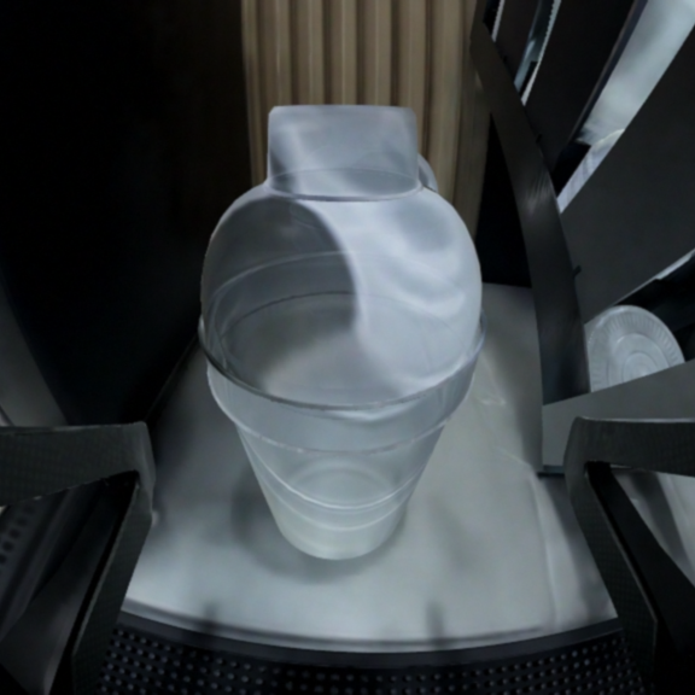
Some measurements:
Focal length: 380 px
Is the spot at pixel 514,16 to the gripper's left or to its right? Right
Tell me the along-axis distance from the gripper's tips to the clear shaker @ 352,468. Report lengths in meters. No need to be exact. 0.03 meters
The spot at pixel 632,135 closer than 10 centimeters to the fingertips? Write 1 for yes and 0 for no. 0
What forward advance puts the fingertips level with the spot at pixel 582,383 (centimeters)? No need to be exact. 9 centimeters
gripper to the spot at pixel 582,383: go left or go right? Right
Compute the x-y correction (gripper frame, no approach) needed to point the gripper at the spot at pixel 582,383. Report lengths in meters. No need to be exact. Right 0.13 meters, down 0.02 meters
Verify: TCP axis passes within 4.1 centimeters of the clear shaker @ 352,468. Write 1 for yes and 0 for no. 1
